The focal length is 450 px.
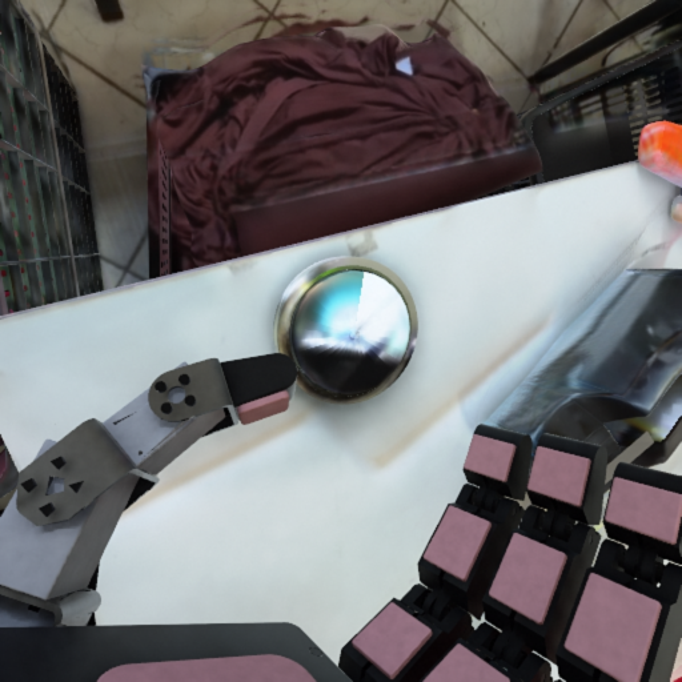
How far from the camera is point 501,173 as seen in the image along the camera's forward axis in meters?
0.746

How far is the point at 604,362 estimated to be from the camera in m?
0.300

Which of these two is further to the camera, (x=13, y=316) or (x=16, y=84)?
(x=16, y=84)

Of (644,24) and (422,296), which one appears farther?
(644,24)

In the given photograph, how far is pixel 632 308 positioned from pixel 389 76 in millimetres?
517

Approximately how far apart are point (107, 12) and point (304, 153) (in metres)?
0.579

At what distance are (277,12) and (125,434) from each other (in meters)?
1.081

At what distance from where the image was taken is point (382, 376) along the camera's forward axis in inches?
10.99

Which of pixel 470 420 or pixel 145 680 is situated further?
pixel 470 420

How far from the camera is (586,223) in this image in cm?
33.0

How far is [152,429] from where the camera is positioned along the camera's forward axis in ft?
0.524

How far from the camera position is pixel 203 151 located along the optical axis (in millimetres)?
625

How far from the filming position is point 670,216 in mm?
356

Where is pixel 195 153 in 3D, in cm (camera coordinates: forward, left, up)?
(62.8, 20.2, 25.9)

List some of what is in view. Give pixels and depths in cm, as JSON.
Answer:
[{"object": "shiny silver disc", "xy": [360, 354], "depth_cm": 27.1}, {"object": "black crate", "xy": [76, 228], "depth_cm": 77.0}]

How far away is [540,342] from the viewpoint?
33.8 cm

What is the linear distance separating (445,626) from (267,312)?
0.591 ft

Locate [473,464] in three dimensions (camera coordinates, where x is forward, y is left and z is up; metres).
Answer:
(0.232, -0.068, -0.063)
